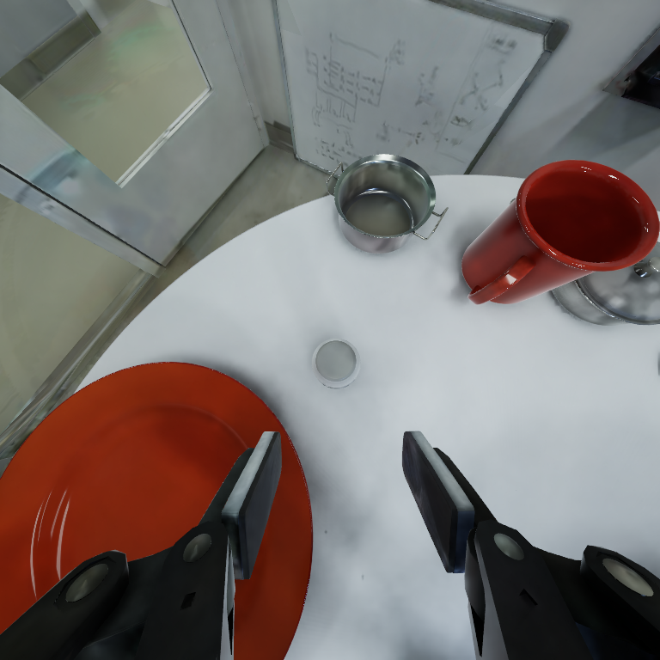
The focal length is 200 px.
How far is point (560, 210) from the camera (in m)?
0.176
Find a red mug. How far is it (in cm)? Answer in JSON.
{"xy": [577, 240], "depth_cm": 17.6}
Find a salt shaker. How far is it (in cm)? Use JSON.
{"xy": [333, 372], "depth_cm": 13.1}
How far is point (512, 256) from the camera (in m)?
0.158
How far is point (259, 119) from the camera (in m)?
1.103
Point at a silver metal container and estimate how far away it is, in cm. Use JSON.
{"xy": [392, 185], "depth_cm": 23.4}
